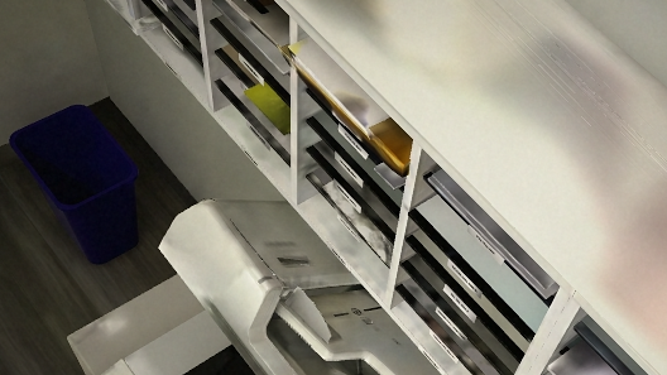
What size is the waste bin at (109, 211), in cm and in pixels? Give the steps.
Real size ≈ 49.8 cm
Edge pixels: (48, 116), (132, 248)
Apparent size = sqrt((132 - 48)^2 + (248 - 116)^2) = 156 px
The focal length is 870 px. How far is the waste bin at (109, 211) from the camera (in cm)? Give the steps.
Distance from the camera = focal length * real size / apparent size = 870 * 49.8 / 156 = 277.7 cm
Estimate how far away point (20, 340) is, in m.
2.773
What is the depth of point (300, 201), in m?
1.413
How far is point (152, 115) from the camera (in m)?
2.878
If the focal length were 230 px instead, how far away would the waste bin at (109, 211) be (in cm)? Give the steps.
Distance from the camera = focal length * real size / apparent size = 230 * 49.8 / 156 = 73.4 cm
